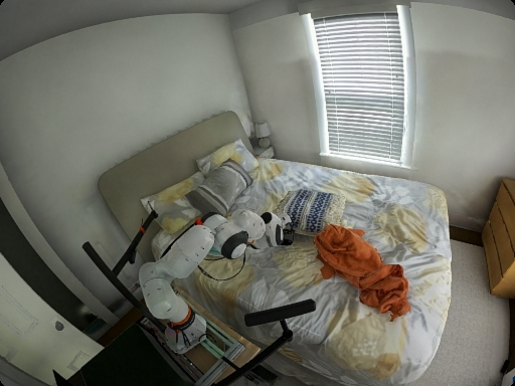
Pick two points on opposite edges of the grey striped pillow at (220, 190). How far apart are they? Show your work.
True size: about 31.1 cm
Edge pixels: (208, 176), (232, 204)
Size in pixels = sqrt((232 - 208)^2 + (204 - 176)^2) = 37 px
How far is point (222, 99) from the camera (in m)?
2.36
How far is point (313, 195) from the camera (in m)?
1.54
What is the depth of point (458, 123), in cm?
134.9
